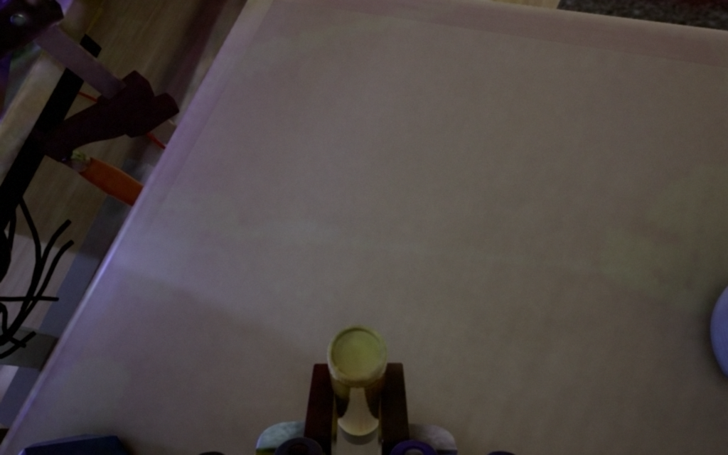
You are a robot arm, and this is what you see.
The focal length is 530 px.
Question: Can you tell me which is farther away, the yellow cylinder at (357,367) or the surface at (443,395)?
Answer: The surface at (443,395)

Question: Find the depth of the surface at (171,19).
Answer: 1589 millimeters

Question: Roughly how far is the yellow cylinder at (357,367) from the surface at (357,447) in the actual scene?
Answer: 144 millimeters

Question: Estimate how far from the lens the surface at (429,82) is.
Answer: 323 millimeters

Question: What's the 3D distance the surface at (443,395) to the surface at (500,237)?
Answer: 86 millimeters

